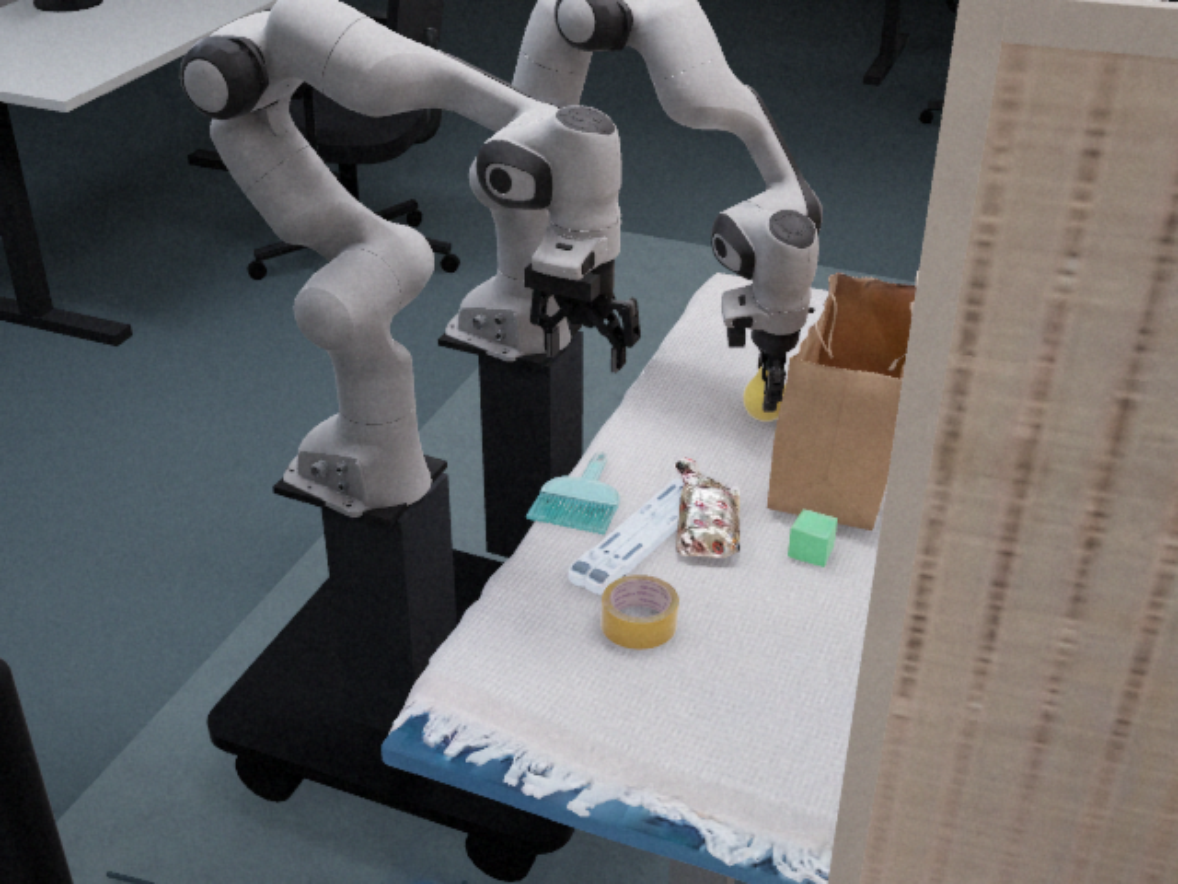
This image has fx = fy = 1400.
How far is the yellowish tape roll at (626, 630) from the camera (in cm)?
181.1
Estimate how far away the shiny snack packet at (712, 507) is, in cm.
200.7
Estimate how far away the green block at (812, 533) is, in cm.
200.0
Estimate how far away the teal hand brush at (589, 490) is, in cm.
213.8
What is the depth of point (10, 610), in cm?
299.7
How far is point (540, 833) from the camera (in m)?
2.296
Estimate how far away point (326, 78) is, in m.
1.723
